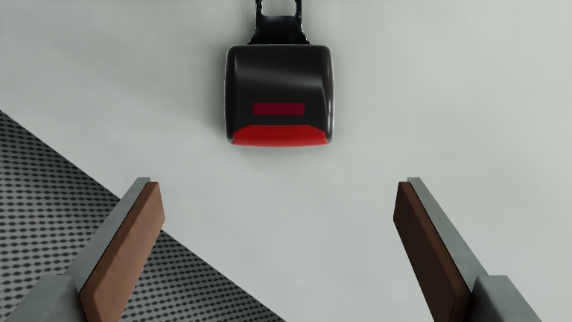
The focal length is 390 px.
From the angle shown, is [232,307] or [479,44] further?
[232,307]

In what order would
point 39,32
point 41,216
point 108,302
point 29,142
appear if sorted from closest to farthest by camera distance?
1. point 108,302
2. point 39,32
3. point 41,216
4. point 29,142

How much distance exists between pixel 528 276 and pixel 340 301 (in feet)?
0.343

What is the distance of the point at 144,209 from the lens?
0.355 feet

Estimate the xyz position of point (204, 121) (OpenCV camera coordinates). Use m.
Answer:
(-0.041, -0.020, 0.194)

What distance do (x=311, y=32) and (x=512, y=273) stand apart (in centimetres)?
16.9

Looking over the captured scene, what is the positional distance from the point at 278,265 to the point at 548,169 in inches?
5.91

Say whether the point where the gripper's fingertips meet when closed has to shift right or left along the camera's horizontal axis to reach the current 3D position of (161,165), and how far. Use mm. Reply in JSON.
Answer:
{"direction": "left", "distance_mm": 62}

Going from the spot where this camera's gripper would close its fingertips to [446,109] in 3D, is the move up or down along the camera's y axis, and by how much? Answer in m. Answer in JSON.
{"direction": "up", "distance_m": 0.038}

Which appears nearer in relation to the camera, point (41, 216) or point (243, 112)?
point (243, 112)

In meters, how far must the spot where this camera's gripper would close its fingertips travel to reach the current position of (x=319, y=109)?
0.054

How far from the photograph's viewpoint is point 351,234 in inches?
8.22

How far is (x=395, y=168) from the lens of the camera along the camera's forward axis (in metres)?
0.200

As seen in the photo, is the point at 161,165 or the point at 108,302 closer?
the point at 108,302

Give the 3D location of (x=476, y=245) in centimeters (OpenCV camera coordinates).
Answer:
(10.3, 4.6, 21.0)

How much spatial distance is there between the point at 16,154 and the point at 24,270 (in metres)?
0.069

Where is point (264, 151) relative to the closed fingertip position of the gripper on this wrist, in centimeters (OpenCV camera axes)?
(-0.9, -1.7, 7.4)

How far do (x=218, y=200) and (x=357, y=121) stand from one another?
82 millimetres

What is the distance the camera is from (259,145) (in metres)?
0.175

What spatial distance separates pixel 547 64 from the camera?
18.7 centimetres

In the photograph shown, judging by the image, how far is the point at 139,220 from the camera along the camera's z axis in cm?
10.5

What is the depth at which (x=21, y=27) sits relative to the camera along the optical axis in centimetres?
18.4

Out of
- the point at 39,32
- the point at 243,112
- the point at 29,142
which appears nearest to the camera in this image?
the point at 243,112

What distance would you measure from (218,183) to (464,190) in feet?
0.422

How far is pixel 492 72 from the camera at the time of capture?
18.8 centimetres

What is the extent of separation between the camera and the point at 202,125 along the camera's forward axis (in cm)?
19.5

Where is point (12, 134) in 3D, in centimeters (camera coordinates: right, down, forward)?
(-15.8, -1.5, 22.3)
